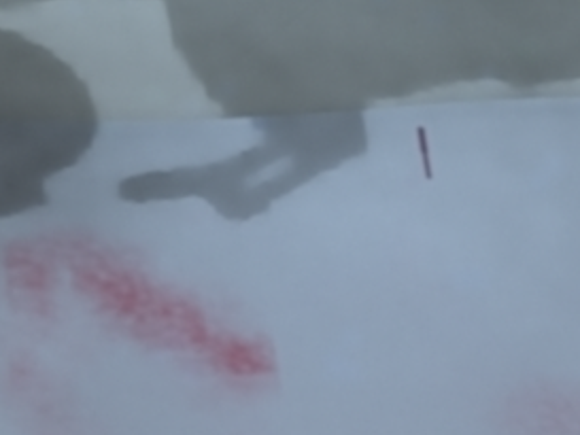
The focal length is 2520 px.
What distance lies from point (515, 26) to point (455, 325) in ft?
0.460

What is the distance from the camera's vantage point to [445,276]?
0.706 m

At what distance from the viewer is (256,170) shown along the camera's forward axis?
71.6cm

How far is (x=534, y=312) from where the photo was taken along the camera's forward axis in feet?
2.312

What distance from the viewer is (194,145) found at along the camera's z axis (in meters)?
0.717

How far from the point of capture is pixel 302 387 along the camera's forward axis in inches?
26.08

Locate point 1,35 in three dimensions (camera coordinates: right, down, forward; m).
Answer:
(-0.083, -0.053, 0.731)

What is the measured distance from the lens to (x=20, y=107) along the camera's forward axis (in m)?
0.712

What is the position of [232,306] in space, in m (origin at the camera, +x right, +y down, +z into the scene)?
(-0.015, 0.024, 0.676)

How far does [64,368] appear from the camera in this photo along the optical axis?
646 millimetres

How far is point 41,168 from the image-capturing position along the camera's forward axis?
2.272 ft

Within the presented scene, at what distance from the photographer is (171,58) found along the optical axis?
2.440 ft

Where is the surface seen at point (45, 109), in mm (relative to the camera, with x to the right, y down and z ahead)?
(-69, -31, 714)
